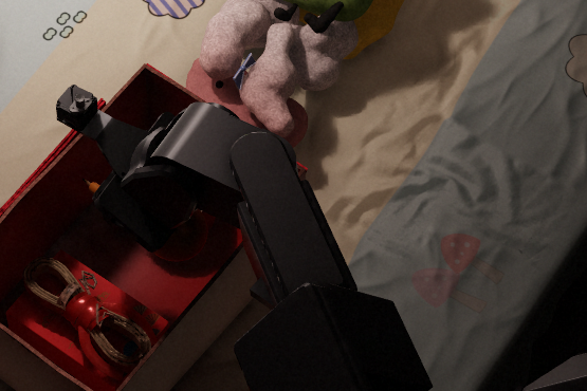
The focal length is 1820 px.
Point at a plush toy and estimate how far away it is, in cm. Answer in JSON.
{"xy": [318, 72], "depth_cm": 169.2}
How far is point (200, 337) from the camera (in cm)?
156.2
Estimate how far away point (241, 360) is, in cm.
126.4
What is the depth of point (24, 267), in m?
1.626
